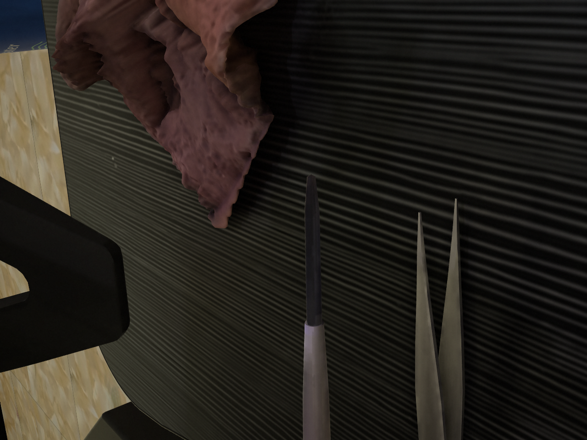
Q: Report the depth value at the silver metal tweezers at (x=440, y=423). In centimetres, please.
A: 17.0 cm
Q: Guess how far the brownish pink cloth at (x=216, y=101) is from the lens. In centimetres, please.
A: 20.7 cm
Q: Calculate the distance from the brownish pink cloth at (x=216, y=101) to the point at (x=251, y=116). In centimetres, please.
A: 1.3 cm
